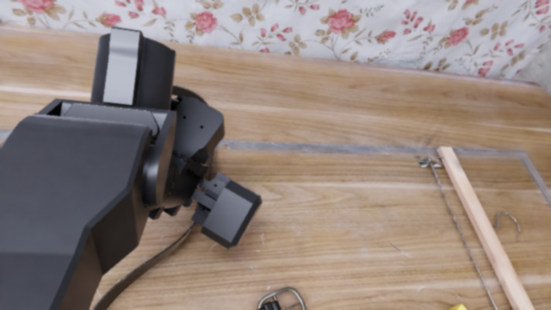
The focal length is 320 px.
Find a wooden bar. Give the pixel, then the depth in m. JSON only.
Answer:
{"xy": [490, 245], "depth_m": 0.547}

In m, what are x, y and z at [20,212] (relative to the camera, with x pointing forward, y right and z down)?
(0.130, -0.102, 0.023)

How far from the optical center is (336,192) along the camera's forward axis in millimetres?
565

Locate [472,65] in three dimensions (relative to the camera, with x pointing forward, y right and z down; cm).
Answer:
(86.5, 52.4, -23.7)

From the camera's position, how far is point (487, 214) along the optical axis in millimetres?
605

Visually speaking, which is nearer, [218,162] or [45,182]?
[45,182]

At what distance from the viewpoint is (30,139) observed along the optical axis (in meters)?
0.153

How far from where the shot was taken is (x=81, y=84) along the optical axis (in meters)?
0.587

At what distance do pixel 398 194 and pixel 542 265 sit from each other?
27.2 centimetres

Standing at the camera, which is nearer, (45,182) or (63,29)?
(45,182)

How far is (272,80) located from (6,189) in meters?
0.597

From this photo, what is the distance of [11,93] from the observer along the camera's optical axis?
548 mm

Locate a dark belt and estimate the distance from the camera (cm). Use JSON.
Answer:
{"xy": [128, 277], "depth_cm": 40.2}

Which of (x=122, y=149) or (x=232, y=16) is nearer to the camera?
(x=122, y=149)

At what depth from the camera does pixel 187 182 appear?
12.00 inches

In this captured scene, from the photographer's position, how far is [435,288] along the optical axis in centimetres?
50.1

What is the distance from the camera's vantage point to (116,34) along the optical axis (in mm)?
218

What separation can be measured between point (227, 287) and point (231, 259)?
0.038 m

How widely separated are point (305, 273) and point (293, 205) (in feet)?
0.358
